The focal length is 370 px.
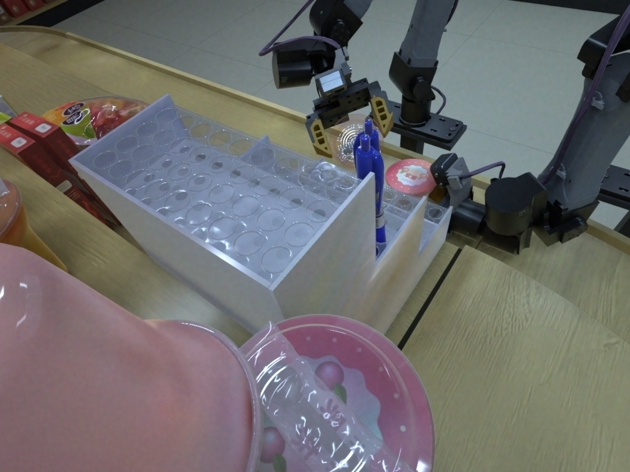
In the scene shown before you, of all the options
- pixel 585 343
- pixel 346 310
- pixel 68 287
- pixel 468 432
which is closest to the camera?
pixel 68 287

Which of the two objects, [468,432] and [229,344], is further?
[468,432]

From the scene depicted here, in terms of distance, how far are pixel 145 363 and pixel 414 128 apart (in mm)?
810

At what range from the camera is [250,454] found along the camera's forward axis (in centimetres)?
11.9

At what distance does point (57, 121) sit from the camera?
595mm

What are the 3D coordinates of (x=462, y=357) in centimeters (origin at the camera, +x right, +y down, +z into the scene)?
(14.8, 12.2, 37.6)

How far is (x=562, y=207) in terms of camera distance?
0.498 metres

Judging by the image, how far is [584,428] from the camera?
327mm

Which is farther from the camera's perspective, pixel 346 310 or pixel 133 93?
pixel 133 93

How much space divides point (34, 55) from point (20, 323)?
1.719m

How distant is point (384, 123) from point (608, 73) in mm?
294

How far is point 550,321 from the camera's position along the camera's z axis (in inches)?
15.23

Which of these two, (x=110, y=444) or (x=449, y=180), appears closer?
(x=110, y=444)

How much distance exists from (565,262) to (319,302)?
540 mm

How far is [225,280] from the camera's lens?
0.680 ft

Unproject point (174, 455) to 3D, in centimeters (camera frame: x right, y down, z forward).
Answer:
(-3.7, 5.7, 9.8)

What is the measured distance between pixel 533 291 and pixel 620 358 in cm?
9.3

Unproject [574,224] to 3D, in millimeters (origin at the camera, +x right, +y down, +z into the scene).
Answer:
(356, -15, 514)

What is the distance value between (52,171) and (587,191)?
670 mm

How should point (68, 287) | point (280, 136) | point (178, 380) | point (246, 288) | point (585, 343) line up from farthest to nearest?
point (280, 136) > point (585, 343) > point (246, 288) > point (178, 380) > point (68, 287)

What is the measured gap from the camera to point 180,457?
0.326 feet

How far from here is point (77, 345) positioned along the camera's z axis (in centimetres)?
7.4

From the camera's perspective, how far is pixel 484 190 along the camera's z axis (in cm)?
69.5
